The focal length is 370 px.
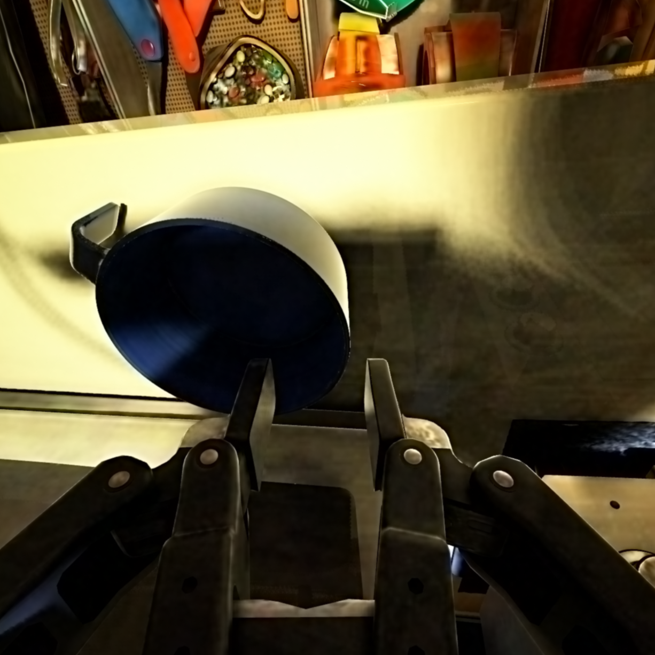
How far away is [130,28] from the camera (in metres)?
0.28

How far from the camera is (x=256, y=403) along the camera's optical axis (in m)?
0.11

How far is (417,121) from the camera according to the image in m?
0.14

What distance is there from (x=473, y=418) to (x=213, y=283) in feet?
0.62

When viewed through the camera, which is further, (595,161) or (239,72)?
(239,72)

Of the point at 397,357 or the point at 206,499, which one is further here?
the point at 397,357

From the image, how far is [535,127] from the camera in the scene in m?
0.14

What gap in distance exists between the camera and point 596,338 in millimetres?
199

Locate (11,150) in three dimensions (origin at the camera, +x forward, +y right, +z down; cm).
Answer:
(16.9, -14.3, -8.0)

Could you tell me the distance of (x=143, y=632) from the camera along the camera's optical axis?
0.15m

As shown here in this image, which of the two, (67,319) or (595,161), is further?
(67,319)

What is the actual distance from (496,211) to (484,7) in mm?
213

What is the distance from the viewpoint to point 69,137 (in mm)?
165

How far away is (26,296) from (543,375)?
31.3cm

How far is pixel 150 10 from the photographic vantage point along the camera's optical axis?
270 millimetres

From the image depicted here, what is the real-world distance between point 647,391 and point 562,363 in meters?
0.06

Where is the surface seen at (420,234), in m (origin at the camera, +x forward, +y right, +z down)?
(0.173, 0.043, -0.043)
